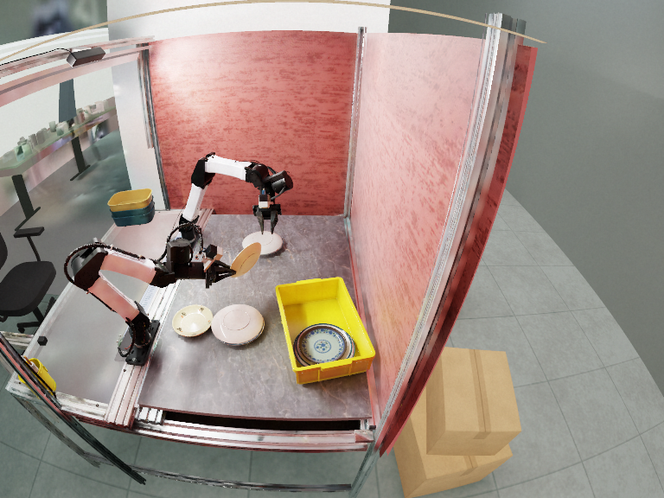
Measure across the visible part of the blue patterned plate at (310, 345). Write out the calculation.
Real size: about 15.2 cm
Edges: (298, 344), (346, 344)
Size in the image = 346 - 298 = 48 px
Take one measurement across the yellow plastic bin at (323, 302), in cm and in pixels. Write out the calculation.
Real size: about 24.2 cm
Edges: (285, 336), (360, 319)
Size in the image = sqrt((360 - 285)^2 + (336 - 319)^2) = 77 px
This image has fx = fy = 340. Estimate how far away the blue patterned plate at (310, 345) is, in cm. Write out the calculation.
Depth = focal length * real size / size in the image = 340 * 15.2 / 48 = 107.7 cm
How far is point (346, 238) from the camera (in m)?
1.598
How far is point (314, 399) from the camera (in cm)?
91.6
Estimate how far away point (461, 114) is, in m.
0.440
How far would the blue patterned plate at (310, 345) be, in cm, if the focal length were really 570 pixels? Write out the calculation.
Depth = focal length * real size / size in the image = 570 * 15.2 / 48 = 180.5 cm
